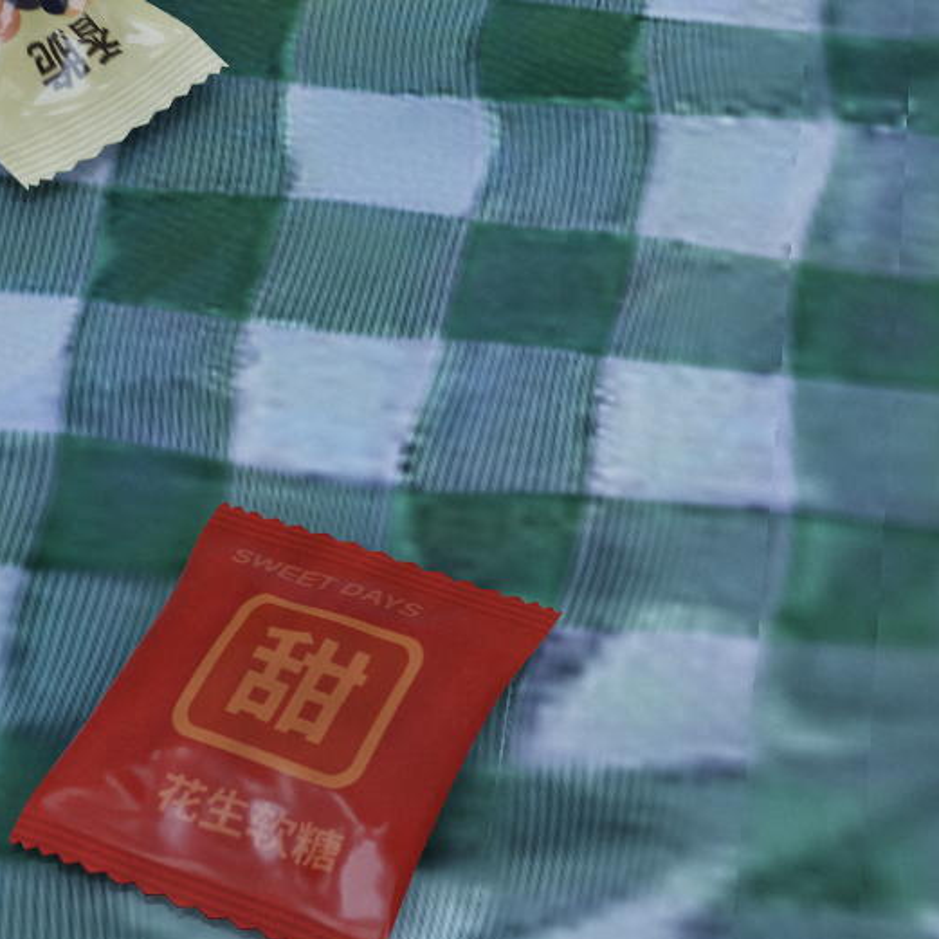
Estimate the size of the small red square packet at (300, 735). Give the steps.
Physical size ~ 5.3 cm
Endpoints: (135, 647), (441, 810)
Size in pixels = sqrt((441 - 135)**2 + (810 - 647)**2) = 347 px
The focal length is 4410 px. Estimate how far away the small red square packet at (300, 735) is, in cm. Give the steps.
Depth = focal length * physical size / size in pixels = 4410 * 5.3 / 347 = 67.4 cm
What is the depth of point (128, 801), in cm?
62.6
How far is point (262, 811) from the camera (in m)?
0.625
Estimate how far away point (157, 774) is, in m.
0.627
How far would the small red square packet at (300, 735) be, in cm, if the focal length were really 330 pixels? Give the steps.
Depth = focal length * physical size / size in pixels = 330 * 5.3 / 347 = 5.0 cm
